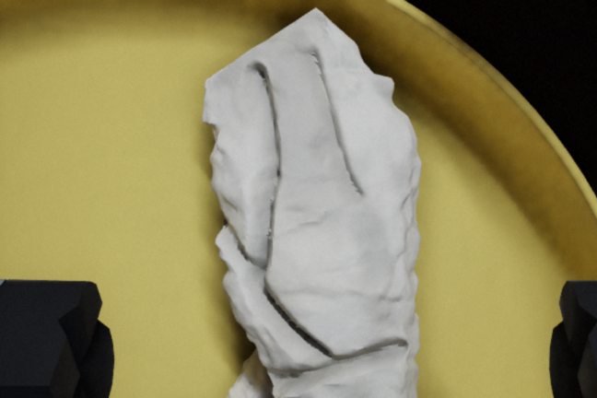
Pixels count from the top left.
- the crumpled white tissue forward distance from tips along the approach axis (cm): 2.5
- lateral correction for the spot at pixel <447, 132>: right
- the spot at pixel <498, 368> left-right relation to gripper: right
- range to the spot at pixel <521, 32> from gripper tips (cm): 8.3
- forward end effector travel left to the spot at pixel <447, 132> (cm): 6.1
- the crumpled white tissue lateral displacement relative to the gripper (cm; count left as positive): -0.2
